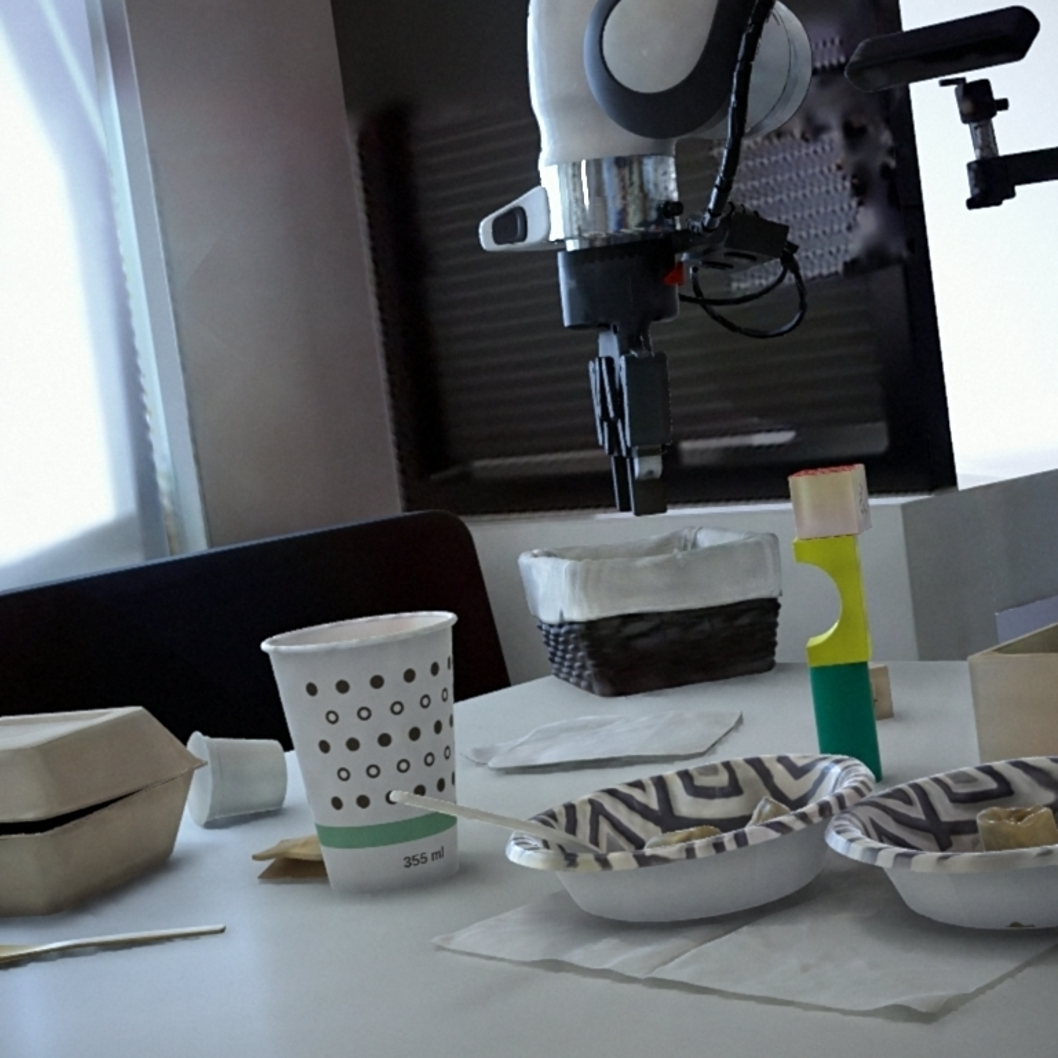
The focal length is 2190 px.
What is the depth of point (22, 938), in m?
0.970
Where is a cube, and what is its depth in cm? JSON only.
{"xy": [823, 495], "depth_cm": 103.1}
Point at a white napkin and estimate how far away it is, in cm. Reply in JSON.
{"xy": [667, 736], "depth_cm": 122.5}
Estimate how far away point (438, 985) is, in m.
0.801
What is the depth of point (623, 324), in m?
1.381
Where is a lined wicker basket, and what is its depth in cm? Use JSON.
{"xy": [619, 597], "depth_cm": 140.1}
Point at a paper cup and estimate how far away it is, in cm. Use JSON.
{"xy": [365, 745], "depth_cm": 94.9}
